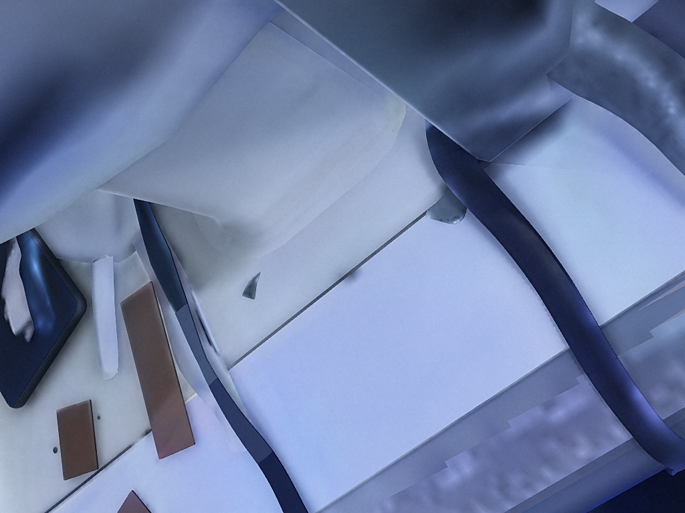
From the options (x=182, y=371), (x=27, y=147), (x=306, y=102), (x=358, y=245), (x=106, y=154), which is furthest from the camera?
(x=182, y=371)

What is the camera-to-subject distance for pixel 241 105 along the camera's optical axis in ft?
0.885

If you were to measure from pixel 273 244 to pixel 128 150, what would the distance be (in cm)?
10.2

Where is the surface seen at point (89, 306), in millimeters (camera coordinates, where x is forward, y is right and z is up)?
(399, -134, -27)

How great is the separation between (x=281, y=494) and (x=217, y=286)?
100 mm

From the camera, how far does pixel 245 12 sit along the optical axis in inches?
8.94

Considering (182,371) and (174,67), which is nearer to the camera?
(174,67)

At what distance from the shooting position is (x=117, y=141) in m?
0.244

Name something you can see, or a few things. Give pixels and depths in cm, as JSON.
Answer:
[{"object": "brown rectangular block", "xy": [73, 425], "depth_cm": 39.1}, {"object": "long dark strip", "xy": [540, 256], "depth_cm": 27.3}, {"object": "white strip", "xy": [106, 340], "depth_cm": 38.5}, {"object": "long brown strip", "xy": [166, 386], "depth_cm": 36.1}]

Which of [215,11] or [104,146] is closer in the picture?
[215,11]

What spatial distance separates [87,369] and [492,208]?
23.4 cm

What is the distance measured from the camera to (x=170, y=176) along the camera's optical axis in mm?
285

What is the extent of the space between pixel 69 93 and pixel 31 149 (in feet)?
0.080

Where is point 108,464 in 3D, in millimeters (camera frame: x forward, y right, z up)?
(377, -117, -104)

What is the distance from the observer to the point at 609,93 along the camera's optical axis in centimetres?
25.1

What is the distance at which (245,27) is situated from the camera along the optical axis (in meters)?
0.233

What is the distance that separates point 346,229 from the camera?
0.322m

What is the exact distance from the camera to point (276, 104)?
27.9cm
